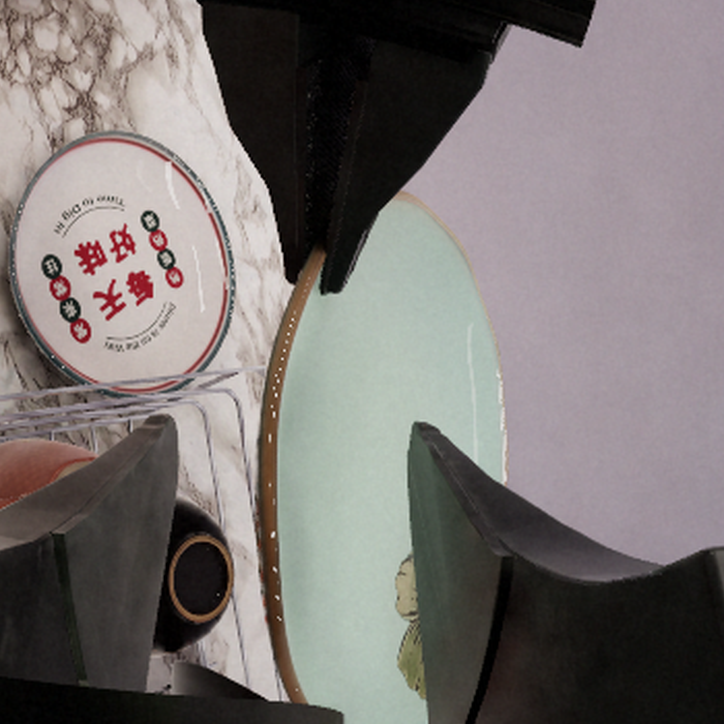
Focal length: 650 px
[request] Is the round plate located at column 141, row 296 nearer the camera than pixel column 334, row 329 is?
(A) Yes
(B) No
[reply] B
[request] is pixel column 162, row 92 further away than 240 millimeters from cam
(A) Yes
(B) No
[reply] A
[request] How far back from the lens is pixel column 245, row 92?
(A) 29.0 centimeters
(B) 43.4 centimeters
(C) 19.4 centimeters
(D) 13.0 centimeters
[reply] D
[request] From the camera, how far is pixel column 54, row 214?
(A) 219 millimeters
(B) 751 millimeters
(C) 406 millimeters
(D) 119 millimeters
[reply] C
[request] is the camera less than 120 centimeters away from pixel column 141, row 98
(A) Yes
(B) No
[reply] A
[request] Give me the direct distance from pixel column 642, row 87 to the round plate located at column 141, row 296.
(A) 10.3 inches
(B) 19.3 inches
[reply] B
